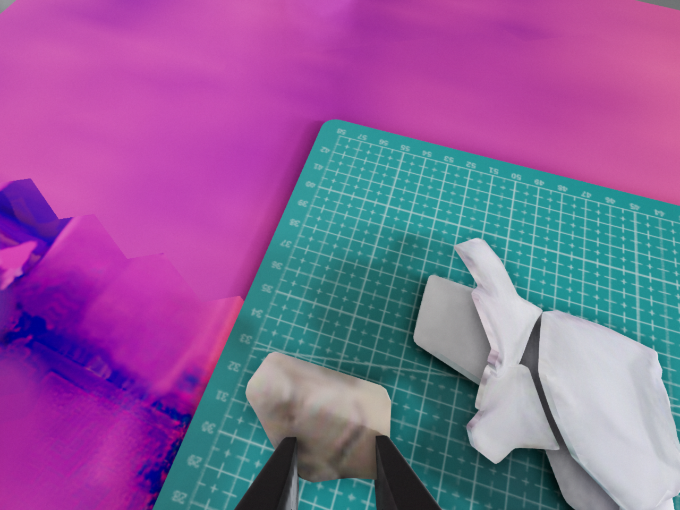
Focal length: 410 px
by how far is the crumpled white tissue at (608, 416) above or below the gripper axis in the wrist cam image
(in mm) 3 millimetres up.
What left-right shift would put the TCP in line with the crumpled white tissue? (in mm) 72 millimetres to the right.
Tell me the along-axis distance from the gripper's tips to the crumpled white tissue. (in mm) Roughly 9 millimetres.
